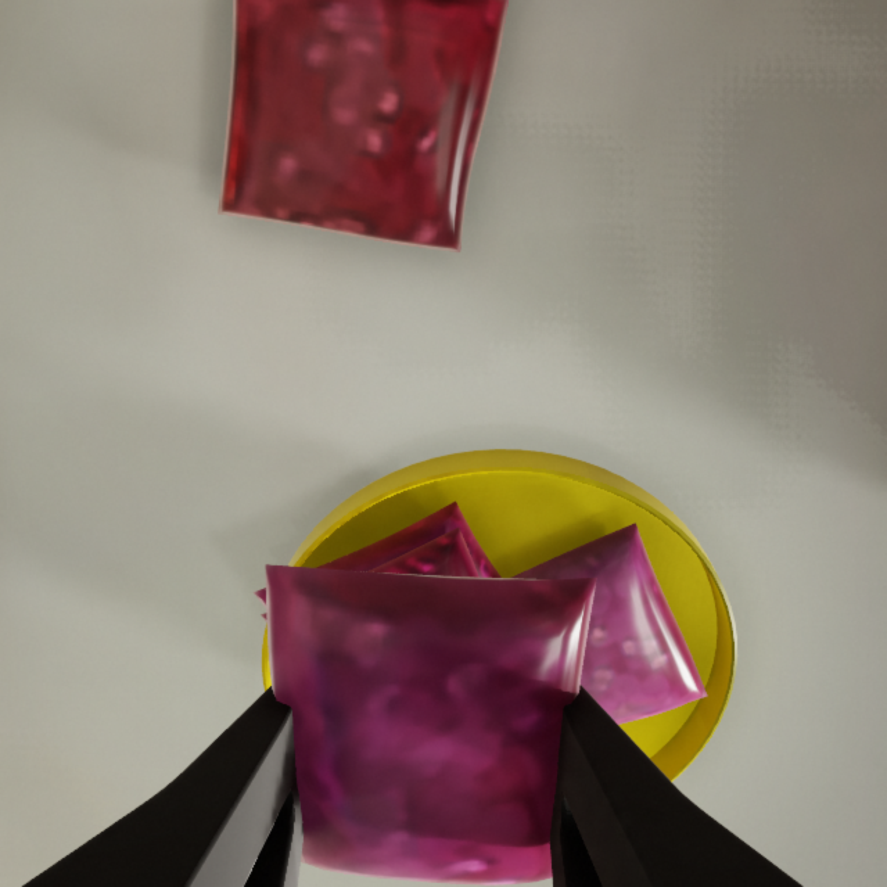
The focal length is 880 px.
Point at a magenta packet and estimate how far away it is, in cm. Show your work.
Pixel: (374, 731)
Edges: (292, 721), (561, 732)
Apparent span = √((561 − 292)² + (732 − 721)²) = 269 px
Real span ≈ 3.1 cm
Depth = focal length × real span ÷ apparent span = 880 × 3.1 ÷ 269 = 10.1 cm
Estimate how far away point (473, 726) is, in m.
0.100
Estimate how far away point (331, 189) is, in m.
0.162
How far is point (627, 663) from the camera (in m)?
0.206
